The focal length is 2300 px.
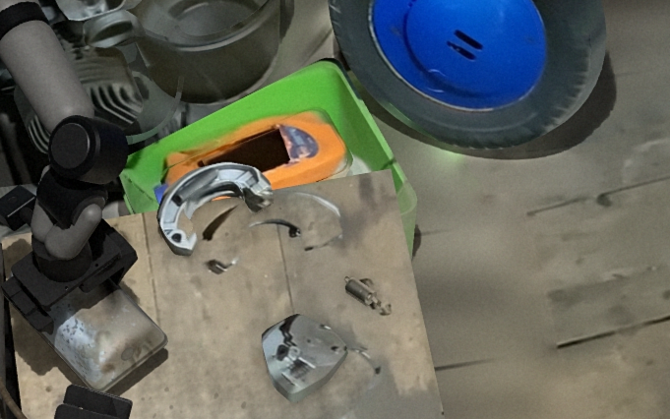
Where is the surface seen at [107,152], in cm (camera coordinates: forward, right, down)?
(231.0, -22.7, -5.7)

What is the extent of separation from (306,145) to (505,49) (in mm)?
286

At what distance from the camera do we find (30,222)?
2.449 meters

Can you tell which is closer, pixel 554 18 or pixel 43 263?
pixel 43 263

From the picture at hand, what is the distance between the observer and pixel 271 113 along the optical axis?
2.903 meters

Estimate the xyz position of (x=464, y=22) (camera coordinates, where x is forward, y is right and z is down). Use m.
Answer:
(2.745, 0.155, -0.224)

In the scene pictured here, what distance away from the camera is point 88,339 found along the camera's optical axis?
8.133ft

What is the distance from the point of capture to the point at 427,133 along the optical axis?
292.8cm

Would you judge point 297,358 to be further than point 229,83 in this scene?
No

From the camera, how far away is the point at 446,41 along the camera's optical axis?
109.27 inches

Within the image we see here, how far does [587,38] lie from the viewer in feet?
8.925

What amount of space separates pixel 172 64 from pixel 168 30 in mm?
172

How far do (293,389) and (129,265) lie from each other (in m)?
0.224

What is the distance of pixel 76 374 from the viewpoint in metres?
2.510

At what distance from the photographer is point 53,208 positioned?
7.707 feet

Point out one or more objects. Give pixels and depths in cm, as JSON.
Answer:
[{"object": "wheel", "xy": [464, 42], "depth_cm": 276.7}, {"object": "grey brake shoe", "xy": [205, 191], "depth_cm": 264.3}]

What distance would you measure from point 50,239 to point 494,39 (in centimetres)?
65.4

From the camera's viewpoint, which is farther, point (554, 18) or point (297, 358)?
point (554, 18)
